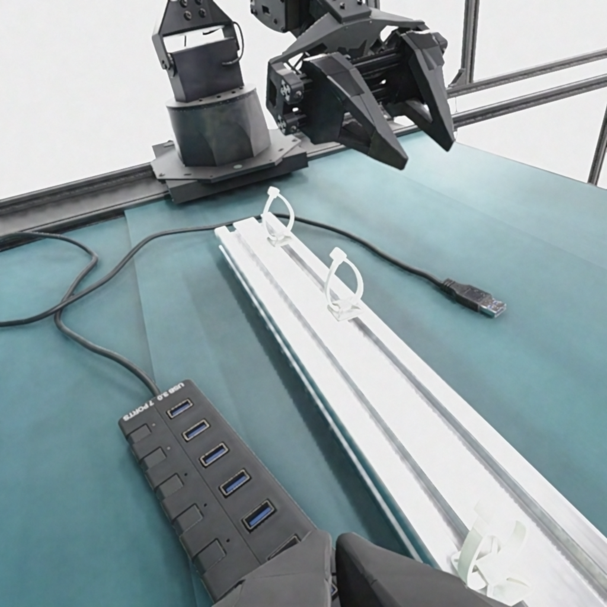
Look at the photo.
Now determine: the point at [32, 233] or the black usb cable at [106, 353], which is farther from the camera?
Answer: the point at [32, 233]
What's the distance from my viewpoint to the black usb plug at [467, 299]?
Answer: 0.307 m
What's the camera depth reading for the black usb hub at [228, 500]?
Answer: 0.196 m
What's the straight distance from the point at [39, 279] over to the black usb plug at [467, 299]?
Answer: 0.424 m
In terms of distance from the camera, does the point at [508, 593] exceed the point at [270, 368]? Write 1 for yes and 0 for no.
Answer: 0
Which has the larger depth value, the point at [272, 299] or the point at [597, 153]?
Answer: the point at [597, 153]
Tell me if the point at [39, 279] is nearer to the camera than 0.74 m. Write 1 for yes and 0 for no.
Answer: 1
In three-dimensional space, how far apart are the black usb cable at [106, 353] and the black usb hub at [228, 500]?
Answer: 0.159 m
